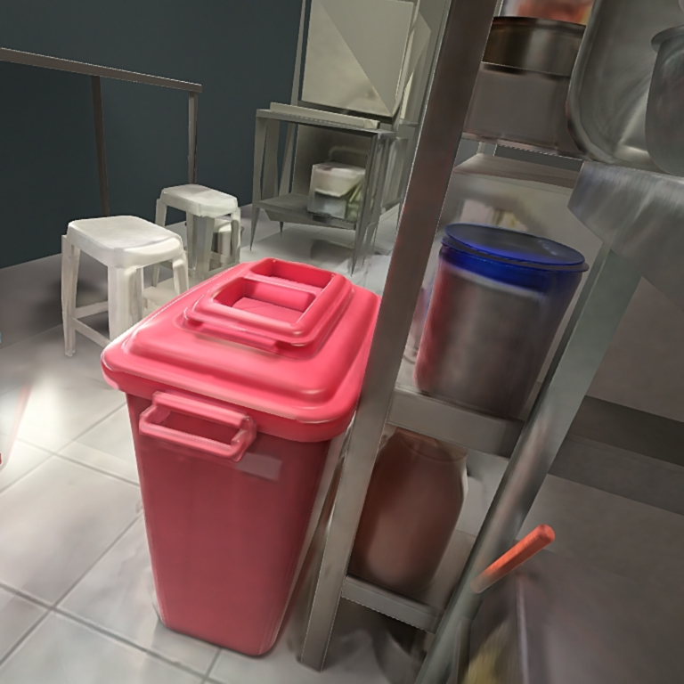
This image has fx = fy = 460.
[INFO] depth order the pink bin at column 255, row 522 vs the blue disc at column 530, row 249 - farther: pink bin
[INFO] the surface at column 228, row 629 → the pink bin at column 255, row 522 length (cm): 27.8
[INFO] the white stool at column 107, row 238 vs the surface at column 228, row 629 nearer: surface at column 228, row 629
[INFO] camera-to-surface at column 333, row 344 distance (cm): 61.9
